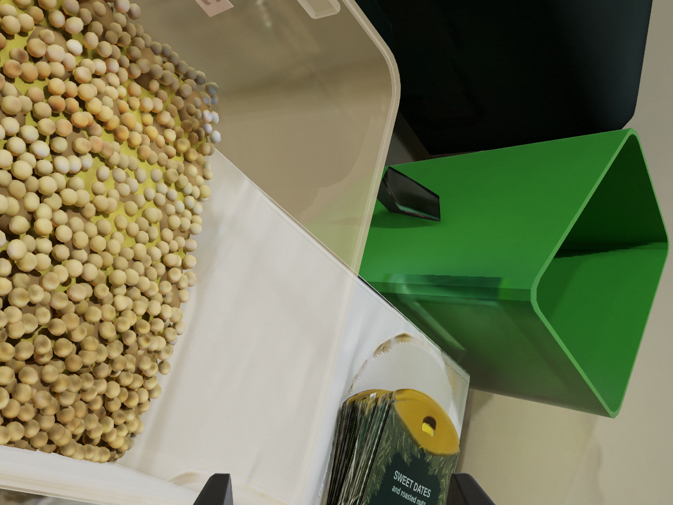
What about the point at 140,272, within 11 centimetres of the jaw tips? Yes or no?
No.

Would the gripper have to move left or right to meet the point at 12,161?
Left.

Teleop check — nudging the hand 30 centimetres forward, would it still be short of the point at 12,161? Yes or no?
No.

